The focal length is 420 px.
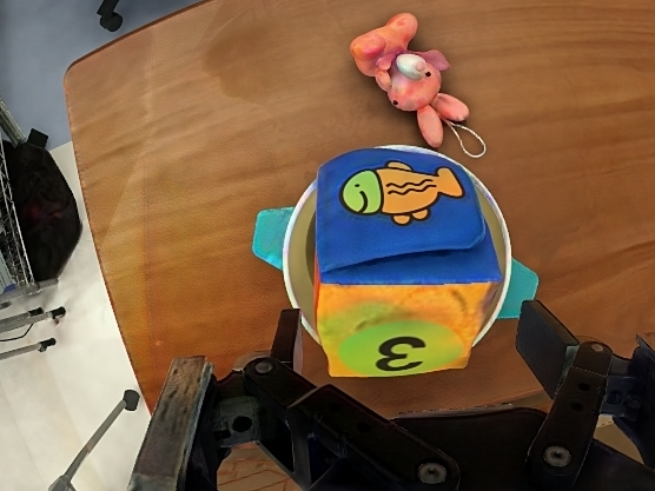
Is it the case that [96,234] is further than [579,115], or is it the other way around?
[96,234]

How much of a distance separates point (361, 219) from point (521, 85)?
0.179 m

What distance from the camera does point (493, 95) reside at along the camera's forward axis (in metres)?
0.260

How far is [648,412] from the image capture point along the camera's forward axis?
0.298ft

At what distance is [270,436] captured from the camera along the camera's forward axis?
109mm

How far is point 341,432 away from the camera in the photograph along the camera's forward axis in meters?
0.078

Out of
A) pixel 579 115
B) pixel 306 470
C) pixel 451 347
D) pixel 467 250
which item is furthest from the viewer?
pixel 579 115

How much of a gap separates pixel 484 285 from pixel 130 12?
4.275ft

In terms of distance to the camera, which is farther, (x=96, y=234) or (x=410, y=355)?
(x=96, y=234)

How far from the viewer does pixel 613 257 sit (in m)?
0.262

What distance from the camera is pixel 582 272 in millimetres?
266

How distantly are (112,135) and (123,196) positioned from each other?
4.8 cm

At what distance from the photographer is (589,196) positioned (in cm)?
26.0

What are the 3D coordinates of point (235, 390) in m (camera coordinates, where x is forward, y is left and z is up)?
(0.108, 0.025, -0.039)

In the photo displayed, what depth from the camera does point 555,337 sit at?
0.123m

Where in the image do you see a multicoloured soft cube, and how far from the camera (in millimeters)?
[389, 218], 169 millimeters

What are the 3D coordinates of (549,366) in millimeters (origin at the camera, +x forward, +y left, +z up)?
(126, -76, -40)

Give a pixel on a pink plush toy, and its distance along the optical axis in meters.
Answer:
(394, 68), 0.243 meters

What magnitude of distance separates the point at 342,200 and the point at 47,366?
1.457 meters
